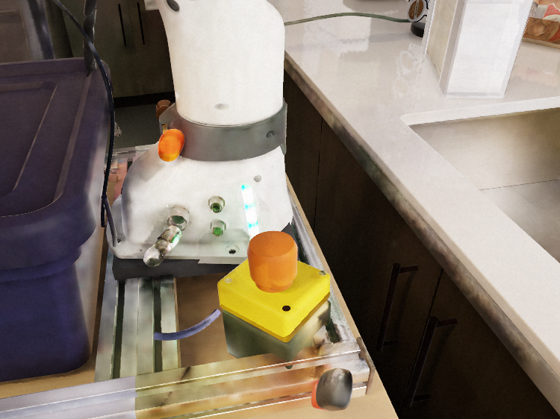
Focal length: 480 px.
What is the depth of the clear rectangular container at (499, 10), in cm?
71.3
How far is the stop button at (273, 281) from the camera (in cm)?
43.4
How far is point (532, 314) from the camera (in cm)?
42.6
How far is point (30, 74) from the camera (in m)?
0.61
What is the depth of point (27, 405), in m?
0.40
